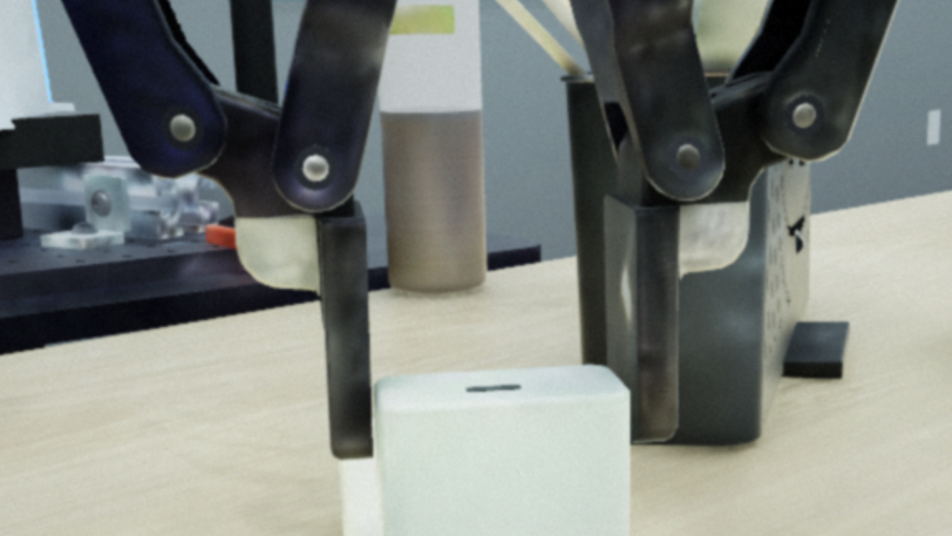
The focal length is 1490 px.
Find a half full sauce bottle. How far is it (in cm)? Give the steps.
Location: (430, 138)
Opposite edges: (381, 139), (482, 136)
Apparent size = √((482 − 381)² + (139 − 136)²) = 101 px
Real size ≈ 4.7 cm
Depth = focal length × real size ÷ apparent size = 1490 × 4.7 ÷ 101 = 69.3 cm
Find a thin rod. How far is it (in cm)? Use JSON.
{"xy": [563, 60], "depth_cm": 43.5}
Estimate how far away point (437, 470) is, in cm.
22.1
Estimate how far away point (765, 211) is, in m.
0.44
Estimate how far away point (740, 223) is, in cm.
23.1
